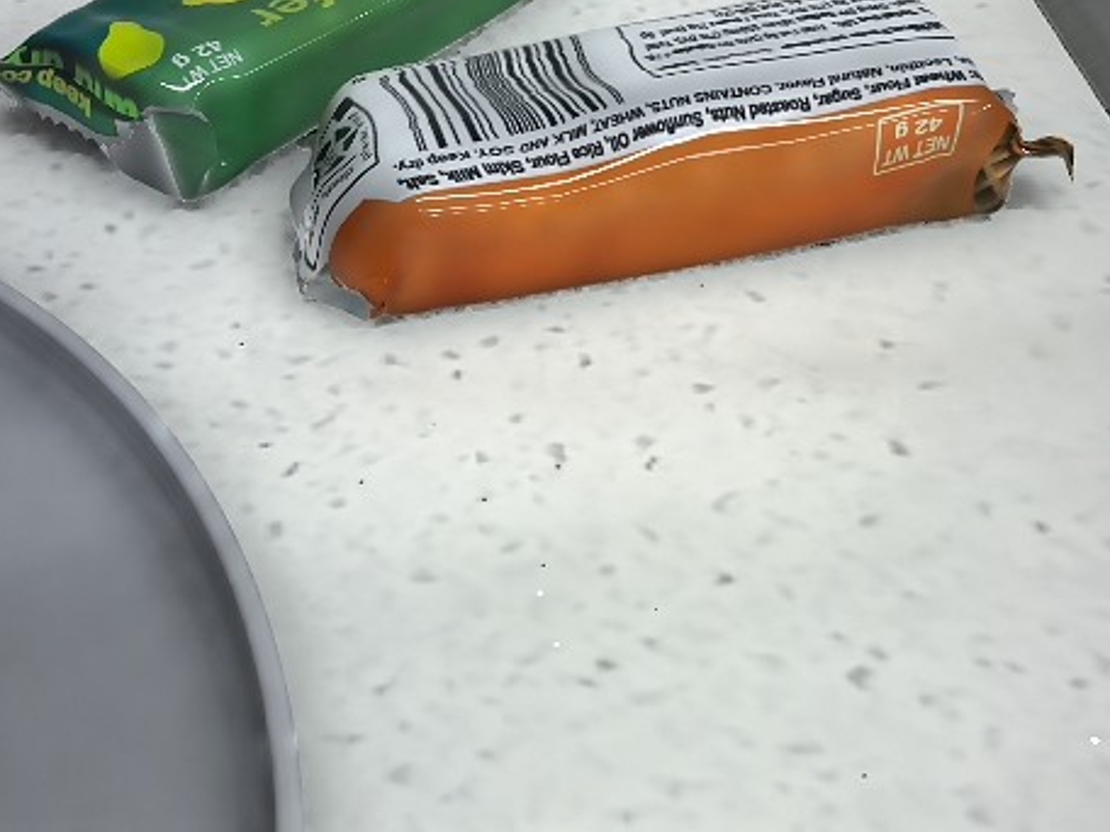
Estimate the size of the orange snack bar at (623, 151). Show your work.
Physical span ≈ 10.8 cm
Opposite edges: (290, 212), (988, 85)
Span in pixels = √((988 − 290)² + (212 − 85)²) = 709 px
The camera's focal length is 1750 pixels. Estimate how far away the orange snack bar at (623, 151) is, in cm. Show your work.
Depth = focal length × physical span ÷ span in pixels = 1750 × 10.8 ÷ 709 = 26.7 cm
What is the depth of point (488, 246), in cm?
26.0
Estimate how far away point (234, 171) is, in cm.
29.2
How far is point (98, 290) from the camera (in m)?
0.275
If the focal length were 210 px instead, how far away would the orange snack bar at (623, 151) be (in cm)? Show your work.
Depth = focal length × physical span ÷ span in pixels = 210 × 10.8 ÷ 709 = 3.2 cm
